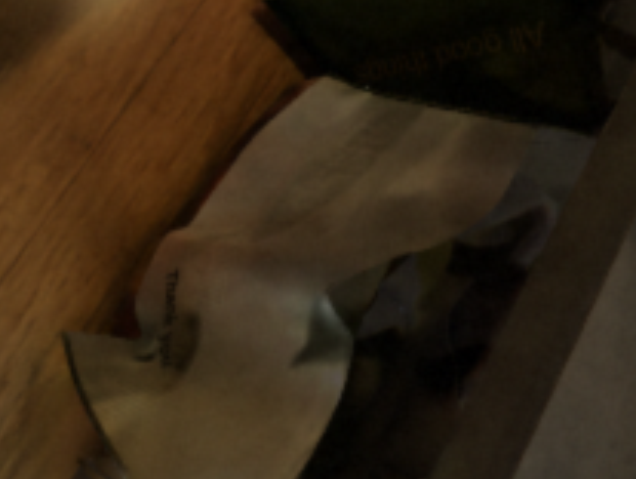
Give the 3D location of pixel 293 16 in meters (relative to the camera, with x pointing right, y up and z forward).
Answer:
(-0.033, 0.300, 1.299)

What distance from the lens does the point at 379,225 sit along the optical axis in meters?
1.023

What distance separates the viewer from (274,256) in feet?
3.464

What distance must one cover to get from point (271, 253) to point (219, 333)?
0.332 feet

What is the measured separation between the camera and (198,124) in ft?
4.271

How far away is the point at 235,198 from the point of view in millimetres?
1257

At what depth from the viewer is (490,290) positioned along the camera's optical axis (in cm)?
113.7

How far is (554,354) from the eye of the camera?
634 millimetres

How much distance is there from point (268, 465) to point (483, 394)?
280 millimetres

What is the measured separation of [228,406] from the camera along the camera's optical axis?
100.3cm

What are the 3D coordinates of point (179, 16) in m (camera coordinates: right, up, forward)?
(-0.181, 0.294, 1.287)

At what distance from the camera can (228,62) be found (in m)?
1.317

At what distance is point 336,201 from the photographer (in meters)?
1.131

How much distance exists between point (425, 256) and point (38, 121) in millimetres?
503

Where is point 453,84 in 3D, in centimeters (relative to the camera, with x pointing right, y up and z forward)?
(17.2, 19.8, 122.1)

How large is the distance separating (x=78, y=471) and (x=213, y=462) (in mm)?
365
